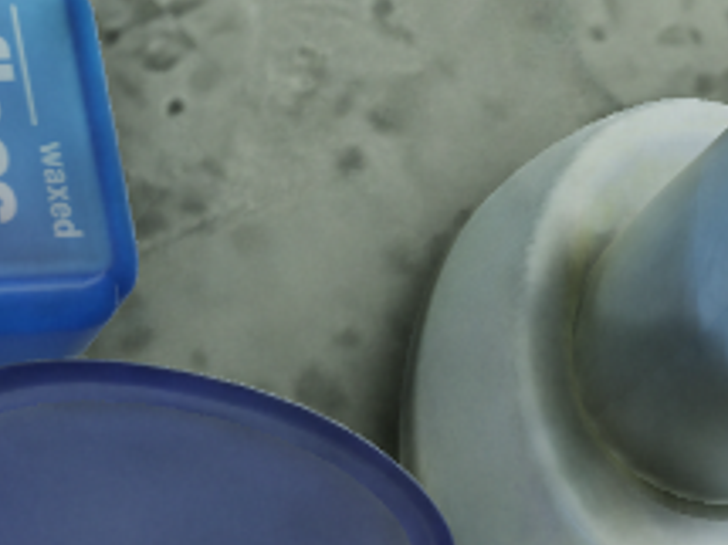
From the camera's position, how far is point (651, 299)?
1.517 feet

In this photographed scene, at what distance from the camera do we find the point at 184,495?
426 mm

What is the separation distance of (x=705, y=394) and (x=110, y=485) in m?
0.065

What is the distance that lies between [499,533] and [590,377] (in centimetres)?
1.8

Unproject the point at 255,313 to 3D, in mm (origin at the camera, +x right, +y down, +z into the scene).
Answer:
(-11, 4, 499)

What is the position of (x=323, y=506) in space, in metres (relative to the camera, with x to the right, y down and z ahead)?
(-0.004, 0.020, 0.430)

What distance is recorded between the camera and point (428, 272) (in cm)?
50.8

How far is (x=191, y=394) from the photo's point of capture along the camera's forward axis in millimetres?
429

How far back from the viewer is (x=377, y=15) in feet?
1.699

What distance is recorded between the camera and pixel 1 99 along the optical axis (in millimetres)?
480

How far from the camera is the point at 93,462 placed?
0.424 m

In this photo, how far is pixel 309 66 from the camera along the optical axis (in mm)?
513

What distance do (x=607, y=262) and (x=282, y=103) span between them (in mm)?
48

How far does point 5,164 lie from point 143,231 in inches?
1.01

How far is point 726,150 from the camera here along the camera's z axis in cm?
45.5

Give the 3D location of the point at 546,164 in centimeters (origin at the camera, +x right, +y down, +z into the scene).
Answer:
(1.8, -1.1, 49.3)
